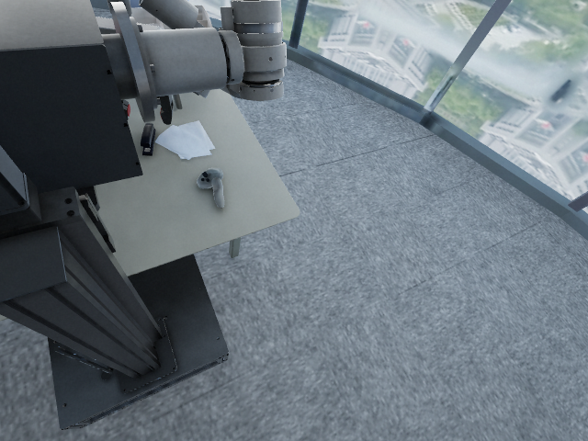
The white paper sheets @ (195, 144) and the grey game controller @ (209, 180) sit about 18.4 cm from each other.
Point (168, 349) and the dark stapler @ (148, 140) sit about 69.9 cm from each other.
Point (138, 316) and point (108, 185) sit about 43.6 cm from each other.
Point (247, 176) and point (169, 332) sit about 60.7 cm from each other.
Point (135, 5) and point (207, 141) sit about 55.3 cm from each other.
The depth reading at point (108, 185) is 98.7 cm.
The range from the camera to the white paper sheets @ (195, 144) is 113.7 cm.
